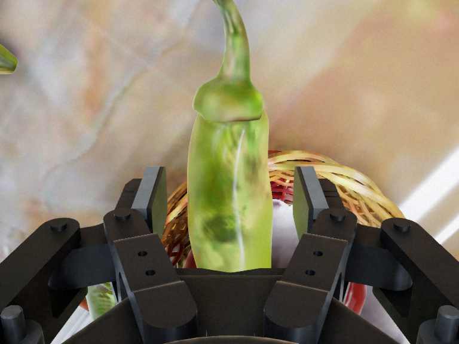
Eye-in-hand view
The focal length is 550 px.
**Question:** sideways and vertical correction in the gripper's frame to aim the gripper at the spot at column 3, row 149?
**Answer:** 4.8 inches to the left; 0.7 inches down

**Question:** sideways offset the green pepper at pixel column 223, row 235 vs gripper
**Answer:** 0.1 inches to the left

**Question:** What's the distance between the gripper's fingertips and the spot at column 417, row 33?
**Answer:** Approx. 5.3 inches

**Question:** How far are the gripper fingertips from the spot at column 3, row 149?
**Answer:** Approx. 5.9 inches

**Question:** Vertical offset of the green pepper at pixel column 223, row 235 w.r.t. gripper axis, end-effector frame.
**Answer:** 1.0 inches down

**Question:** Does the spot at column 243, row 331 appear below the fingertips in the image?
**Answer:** Yes

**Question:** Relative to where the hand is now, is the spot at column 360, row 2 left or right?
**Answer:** Right

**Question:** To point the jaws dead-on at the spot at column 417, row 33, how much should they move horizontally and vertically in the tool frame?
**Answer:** 3.6 inches to the right; 1.8 inches up

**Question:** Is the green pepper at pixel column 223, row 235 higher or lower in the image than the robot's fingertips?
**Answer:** Lower

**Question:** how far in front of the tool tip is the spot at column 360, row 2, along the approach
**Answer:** Approx. 3.3 inches

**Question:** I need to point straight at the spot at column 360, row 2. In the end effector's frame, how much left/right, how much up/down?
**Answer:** 2.5 inches to the right; 2.3 inches up

